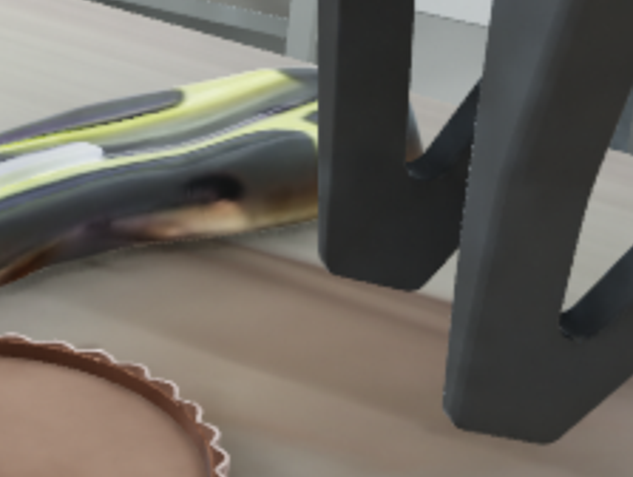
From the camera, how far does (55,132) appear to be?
1.287ft

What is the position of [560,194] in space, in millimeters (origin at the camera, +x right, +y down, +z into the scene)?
(24, -4, 195)

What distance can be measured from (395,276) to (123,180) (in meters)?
0.140

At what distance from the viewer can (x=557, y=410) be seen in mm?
215

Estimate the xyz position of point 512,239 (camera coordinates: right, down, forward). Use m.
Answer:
(0.020, 0.000, 0.197)

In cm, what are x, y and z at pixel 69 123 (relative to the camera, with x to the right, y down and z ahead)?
(-4.9, -2.3, 39.7)

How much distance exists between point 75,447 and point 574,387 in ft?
0.396

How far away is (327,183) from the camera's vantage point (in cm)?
23.7

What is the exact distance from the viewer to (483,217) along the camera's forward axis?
0.650 feet

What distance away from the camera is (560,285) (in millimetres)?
203

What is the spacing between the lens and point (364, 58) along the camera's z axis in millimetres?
230

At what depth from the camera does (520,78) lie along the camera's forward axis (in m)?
0.187

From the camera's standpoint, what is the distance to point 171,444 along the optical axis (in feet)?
1.041

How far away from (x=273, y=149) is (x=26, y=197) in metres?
0.054

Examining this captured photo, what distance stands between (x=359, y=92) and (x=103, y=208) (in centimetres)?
14.9

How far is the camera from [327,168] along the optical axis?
23.6 centimetres
